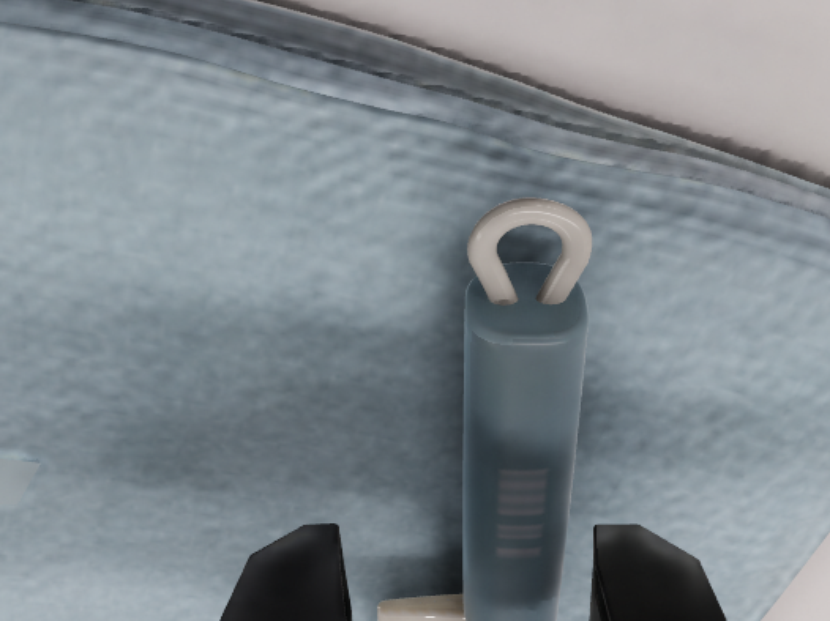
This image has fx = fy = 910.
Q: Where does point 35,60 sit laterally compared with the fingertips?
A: Close to 4.5 cm to the left.
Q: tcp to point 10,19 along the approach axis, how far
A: Approximately 2.2 cm.
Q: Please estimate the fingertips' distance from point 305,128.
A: The gap is 5.6 cm.
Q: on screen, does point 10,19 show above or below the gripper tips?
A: In the image, point 10,19 is above the gripper tips.
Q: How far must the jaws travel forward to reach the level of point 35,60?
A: Around 2.0 cm to go.
